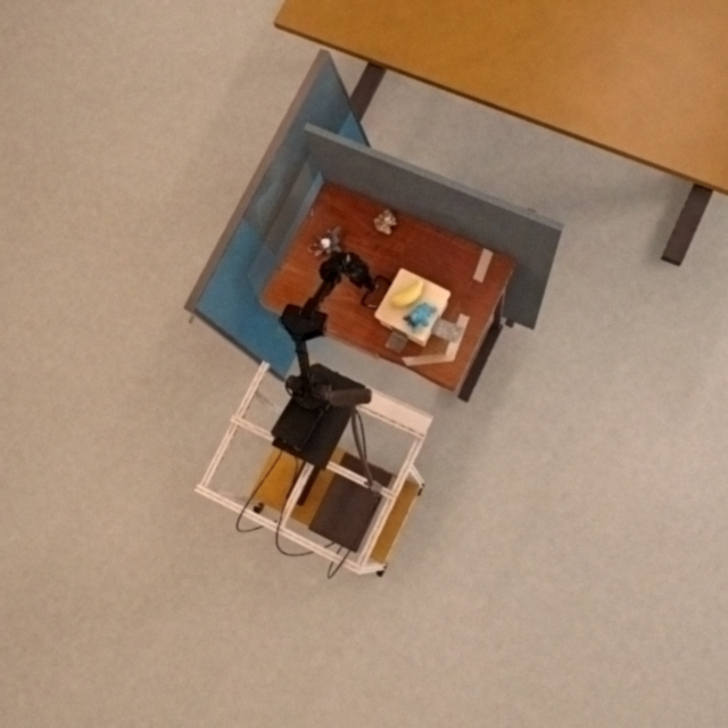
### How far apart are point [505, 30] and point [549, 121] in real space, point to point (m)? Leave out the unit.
0.32

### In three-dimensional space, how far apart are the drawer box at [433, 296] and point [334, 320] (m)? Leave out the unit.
0.30

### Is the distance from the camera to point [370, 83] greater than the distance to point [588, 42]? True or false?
true

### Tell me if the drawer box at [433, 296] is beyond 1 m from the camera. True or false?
true

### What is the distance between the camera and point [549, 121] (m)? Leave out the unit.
2.39

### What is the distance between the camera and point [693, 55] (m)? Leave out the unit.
2.39

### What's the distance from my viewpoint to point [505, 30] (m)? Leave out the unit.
2.47

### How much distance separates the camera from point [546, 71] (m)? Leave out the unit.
2.43

